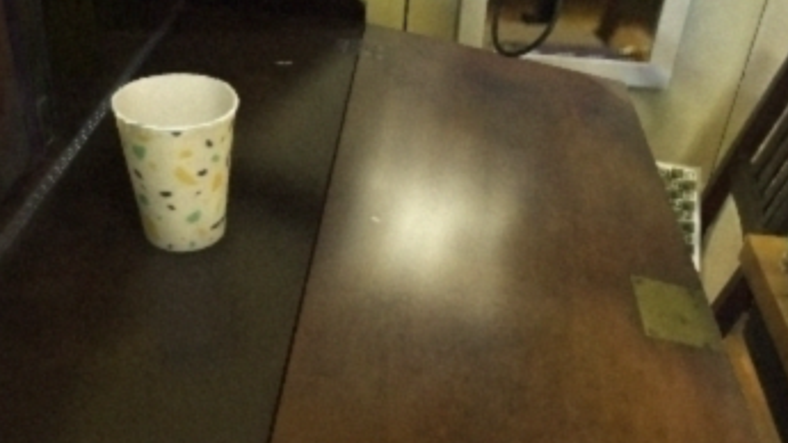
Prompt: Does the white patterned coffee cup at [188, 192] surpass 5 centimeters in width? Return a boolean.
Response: true

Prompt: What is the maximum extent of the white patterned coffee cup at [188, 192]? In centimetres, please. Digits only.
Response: 13.2

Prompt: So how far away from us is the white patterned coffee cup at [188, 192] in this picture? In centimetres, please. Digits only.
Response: 63.4

